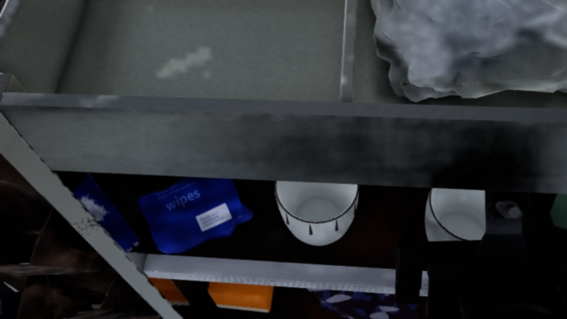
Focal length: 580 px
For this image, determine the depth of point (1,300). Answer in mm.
Approximately 738 millimetres
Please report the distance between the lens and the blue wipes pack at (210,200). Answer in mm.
Approximately 611 millimetres
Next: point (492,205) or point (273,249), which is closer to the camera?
Point (492,205)
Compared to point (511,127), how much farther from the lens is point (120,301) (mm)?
Approximately 431 millimetres
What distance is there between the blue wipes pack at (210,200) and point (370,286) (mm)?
Approximately 188 millimetres
